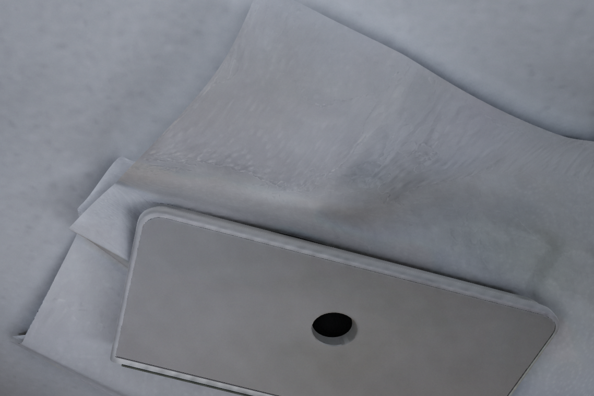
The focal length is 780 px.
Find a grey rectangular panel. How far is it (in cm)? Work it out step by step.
Pixel: (321, 350)
Endpoints: (125, 280), (522, 379)
Size in pixels = √((522 - 125)² + (379 - 280)²) = 409 px
True size ≈ 17.7 cm
Distance = focal length · true size / size in pixels = 780 · 17.7 / 409 = 33.8 cm
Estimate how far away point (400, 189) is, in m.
0.30
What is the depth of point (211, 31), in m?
0.29
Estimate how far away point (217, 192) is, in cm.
30.6
